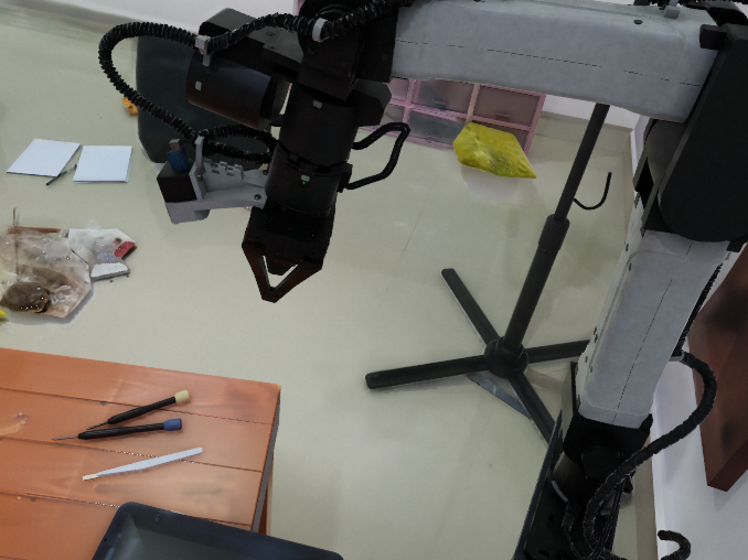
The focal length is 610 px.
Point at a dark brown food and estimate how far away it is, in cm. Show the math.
Position in the image: (21, 300)
Edges: (2, 297), (48, 297)
Apparent size = 48 - 2 = 46 px
Real size ~ 9.8 cm
Distance from the camera = focal length * real size / apparent size = 610 * 9.8 / 46 = 130.0 cm
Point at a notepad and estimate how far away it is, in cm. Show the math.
Position in the image: (94, 169)
Edges: (78, 163), (129, 163)
Apparent size = 129 - 78 = 51 px
Real size ~ 15.3 cm
Distance from the camera = focal length * real size / apparent size = 610 * 15.3 / 51 = 183.0 cm
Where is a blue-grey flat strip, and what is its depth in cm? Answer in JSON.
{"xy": [479, 380], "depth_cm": 133.2}
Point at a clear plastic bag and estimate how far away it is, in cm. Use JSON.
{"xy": [43, 246], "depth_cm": 153.8}
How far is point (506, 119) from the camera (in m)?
2.07
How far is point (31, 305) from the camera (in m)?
1.35
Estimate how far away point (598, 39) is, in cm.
35.3
